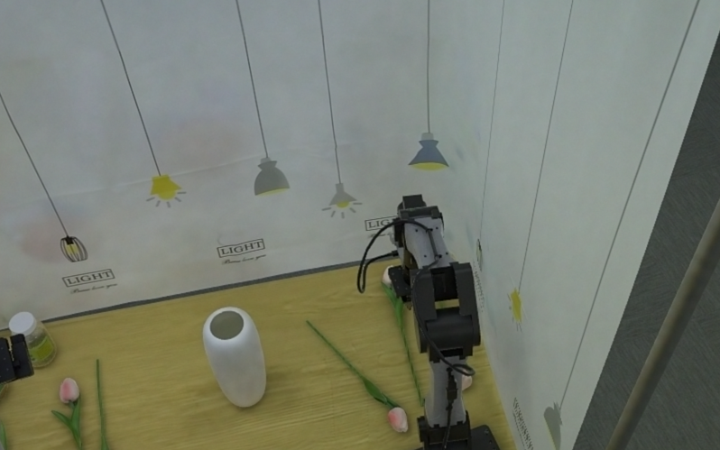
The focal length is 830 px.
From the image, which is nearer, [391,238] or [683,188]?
[391,238]

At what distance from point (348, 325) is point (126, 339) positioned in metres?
0.456

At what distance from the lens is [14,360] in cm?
125.2

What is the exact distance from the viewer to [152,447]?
1556mm

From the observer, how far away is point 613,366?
2.434 m

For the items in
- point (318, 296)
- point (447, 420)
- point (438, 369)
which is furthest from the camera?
point (318, 296)

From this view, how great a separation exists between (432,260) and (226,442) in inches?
23.21

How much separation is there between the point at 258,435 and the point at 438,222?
0.547 meters

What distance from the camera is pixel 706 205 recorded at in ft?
9.160

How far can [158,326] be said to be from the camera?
172.0 cm

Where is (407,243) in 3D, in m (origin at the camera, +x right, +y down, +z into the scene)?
(0.080, 0.032, 1.389)

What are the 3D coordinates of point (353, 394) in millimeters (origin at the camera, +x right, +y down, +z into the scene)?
(-13, 328, 1604)

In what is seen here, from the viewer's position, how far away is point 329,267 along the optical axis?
2.702m

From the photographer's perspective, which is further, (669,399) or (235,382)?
(669,399)

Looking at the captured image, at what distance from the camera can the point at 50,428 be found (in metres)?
1.589

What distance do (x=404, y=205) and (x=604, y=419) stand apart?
3.883ft

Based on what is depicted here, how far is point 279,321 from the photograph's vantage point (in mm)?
1714

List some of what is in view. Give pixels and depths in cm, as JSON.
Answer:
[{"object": "pink tulip", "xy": [388, 285], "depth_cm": 173.9}, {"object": "white vase", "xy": [242, 342], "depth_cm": 142.1}]
